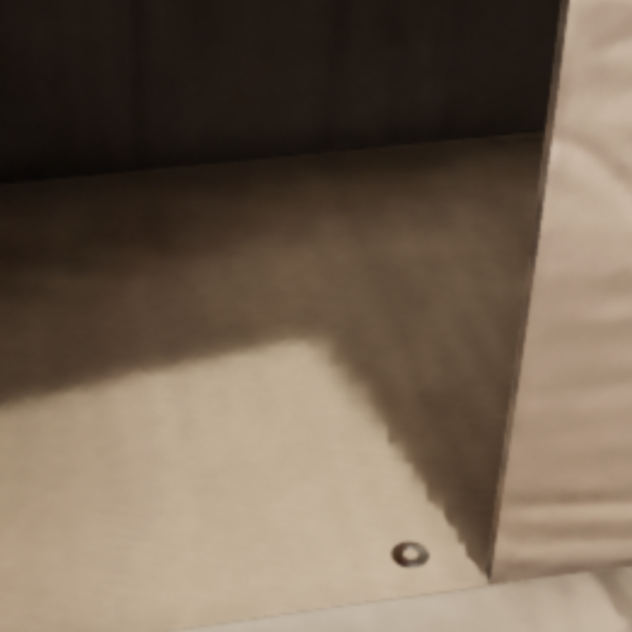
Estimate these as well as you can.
From where the picture was taken, point (75, 543) is about 23.8 cm away.
The distance from point (15, 594) to point (365, 423) is 7.4 cm.
In camera coordinates, point (589, 80) has a depth of 18.0 cm.
Point (442, 420) has a depth from the camera of 26.7 cm.
Measured from the camera, the farther of point (548, 507) and point (365, 423) is point (365, 423).
Straight-line distance, point (589, 80) to point (548, 507): 7.4 cm.
